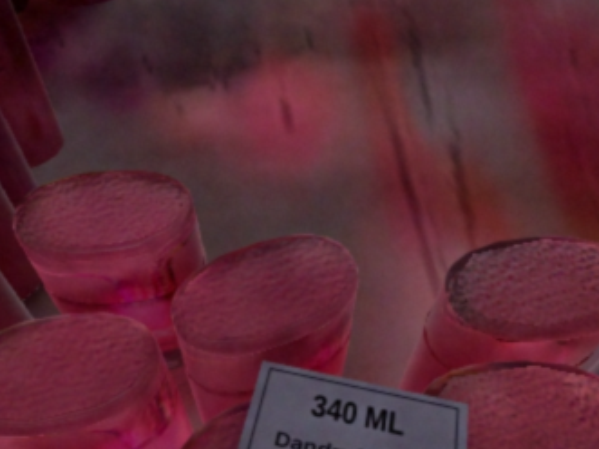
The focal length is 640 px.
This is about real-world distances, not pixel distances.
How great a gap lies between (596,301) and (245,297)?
0.074 m

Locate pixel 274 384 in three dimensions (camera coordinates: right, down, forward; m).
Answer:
(-0.005, 0.031, 0.121)

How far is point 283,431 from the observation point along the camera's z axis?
11.5 centimetres

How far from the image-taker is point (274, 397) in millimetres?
120

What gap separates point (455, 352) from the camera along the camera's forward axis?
0.145m

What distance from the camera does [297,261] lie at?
5.46 inches

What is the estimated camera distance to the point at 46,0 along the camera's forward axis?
1.318 feet

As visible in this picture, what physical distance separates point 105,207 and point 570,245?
0.105m

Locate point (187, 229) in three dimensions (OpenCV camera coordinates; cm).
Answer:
(-2.6, 0.1, 14.7)

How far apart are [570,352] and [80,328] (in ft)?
0.345

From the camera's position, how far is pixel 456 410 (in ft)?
0.393

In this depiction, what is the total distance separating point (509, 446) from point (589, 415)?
1.7 cm

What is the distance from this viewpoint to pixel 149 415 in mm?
131

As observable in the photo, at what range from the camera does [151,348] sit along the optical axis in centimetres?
12.6
